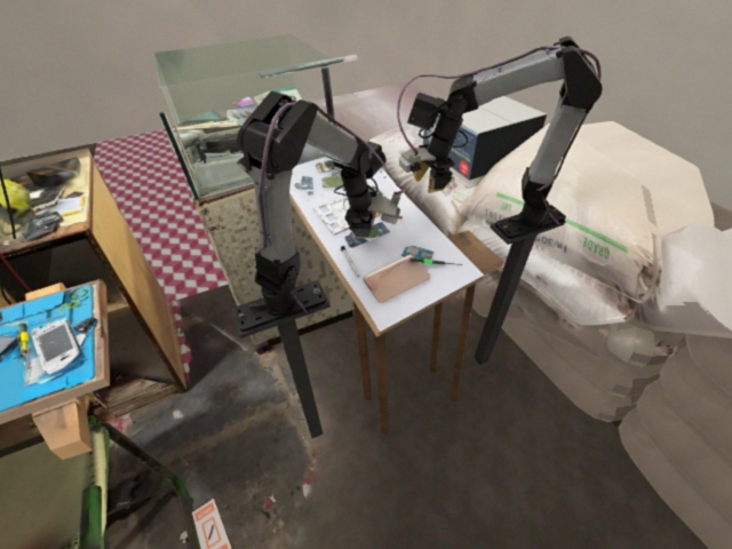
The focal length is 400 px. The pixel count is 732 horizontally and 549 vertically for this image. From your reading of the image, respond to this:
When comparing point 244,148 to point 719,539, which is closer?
point 244,148

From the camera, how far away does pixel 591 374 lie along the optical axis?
1285 mm

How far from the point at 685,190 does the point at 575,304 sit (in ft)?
1.429

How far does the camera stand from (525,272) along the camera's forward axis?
129.5 cm

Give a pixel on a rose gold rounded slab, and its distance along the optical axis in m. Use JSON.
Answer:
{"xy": [395, 273], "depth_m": 1.011}

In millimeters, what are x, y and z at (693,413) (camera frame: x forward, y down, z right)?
(995, 352, 831)

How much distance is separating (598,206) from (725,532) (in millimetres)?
912

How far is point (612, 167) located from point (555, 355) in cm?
69.6

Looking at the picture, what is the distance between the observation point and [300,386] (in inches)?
45.39

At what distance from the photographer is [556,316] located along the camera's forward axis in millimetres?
1263

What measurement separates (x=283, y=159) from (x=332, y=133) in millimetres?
156

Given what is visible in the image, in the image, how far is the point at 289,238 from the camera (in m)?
0.803

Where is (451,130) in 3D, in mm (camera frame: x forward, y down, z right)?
(953, -344, 205)

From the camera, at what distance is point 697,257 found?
0.867m

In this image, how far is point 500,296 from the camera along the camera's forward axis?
1330 millimetres

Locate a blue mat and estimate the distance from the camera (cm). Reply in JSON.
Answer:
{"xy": [7, 388], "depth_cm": 75.0}

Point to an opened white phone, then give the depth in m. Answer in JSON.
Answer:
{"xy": [61, 342], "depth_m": 0.805}

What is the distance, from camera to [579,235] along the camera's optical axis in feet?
3.523

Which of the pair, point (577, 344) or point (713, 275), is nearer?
point (713, 275)

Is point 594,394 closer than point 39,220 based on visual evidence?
No
